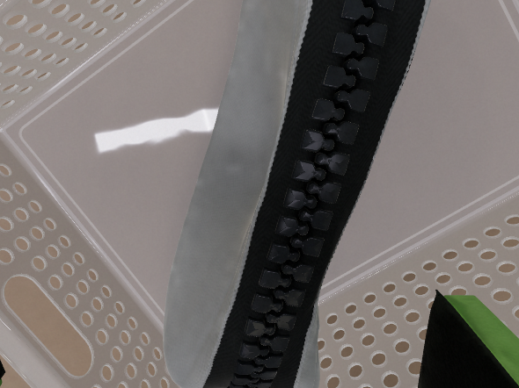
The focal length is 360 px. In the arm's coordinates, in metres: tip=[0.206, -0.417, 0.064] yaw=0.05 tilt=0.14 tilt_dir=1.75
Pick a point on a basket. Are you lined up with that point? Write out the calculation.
Basket: at (93, 171)
Spot straight below the gripper: (221, 194)
Gap right in the image ~ -0.073 m
Gap up in the image ~ 0.003 m
Image right, in the arm's axes = (cos(yaw), sin(yaw)) = (cos(0.05), sin(0.05)) = (0.999, 0.050)
Image up, in the arm's axes = (-sin(yaw), cos(yaw)) = (-0.050, 0.999)
Move = gap right * image right + gap up * image up = -0.073 * (0.999, 0.050) + 0.003 * (-0.050, 0.999) = (-0.073, -0.001) m
Target = tip + move = (0.206, -0.417) + (-0.073, -0.001) = (0.133, -0.418) m
Length of the move = sqrt((-0.073)**2 + (-0.001)**2) = 0.073 m
Lined up (within 0.02 m)? 0.073 >= 0.02, so no
